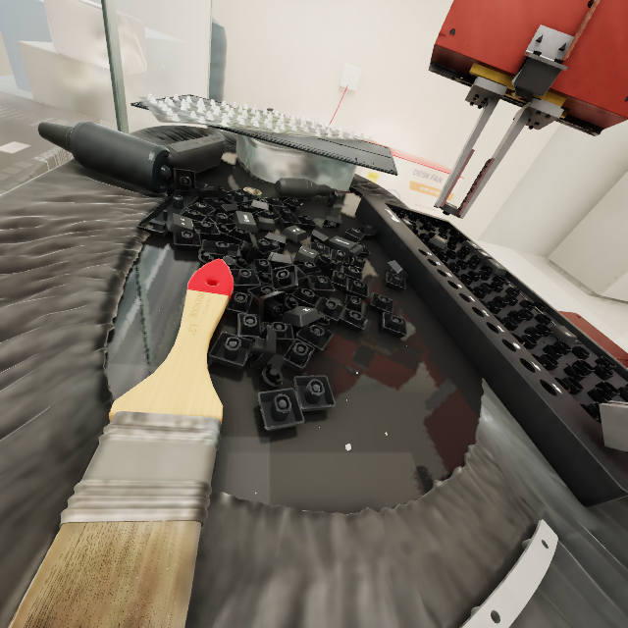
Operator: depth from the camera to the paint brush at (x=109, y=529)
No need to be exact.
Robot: 3 inches.
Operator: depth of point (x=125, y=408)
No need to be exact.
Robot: 4 inches.
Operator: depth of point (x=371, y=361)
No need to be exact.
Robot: 7 inches.
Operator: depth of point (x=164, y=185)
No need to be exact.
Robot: 10 inches.
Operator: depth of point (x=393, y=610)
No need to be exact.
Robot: 4 inches.
